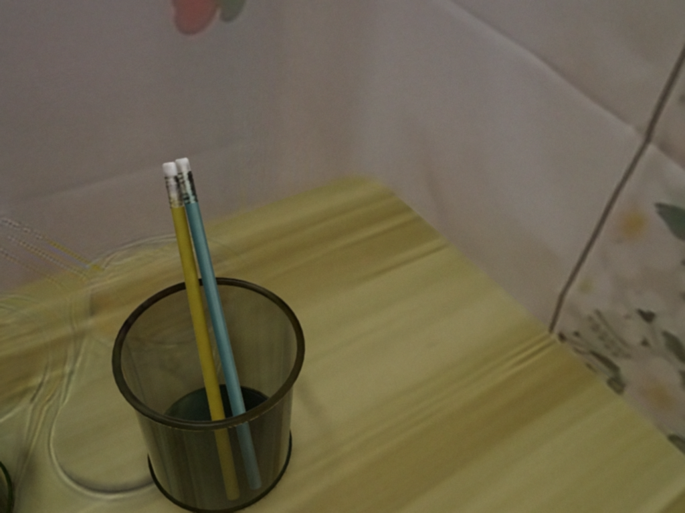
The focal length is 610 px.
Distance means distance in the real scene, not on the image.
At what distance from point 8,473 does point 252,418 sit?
0.553 ft

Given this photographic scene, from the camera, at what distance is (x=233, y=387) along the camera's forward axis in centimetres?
32.8

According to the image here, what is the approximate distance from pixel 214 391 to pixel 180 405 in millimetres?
67

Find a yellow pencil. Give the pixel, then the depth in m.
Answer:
(192,295), 0.315 m

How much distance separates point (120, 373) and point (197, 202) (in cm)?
9.2

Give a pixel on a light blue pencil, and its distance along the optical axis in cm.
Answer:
[223,349], 32.3 cm

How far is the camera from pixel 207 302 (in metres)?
0.320

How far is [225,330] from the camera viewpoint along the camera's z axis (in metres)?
0.323

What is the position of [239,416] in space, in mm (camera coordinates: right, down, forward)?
(-45, 71, 268)

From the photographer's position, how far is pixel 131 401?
0.269m

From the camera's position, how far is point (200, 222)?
0.313 m

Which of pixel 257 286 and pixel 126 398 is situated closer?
pixel 126 398

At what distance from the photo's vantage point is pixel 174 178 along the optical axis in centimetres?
30.6

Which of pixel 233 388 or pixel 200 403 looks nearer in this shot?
pixel 233 388

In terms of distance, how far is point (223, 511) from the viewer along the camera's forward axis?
332 millimetres

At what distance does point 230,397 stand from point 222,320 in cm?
4.3

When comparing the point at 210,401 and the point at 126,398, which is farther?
the point at 210,401

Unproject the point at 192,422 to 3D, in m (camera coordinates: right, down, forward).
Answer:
(-0.065, 0.072, 0.264)

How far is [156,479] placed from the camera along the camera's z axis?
1.121 ft
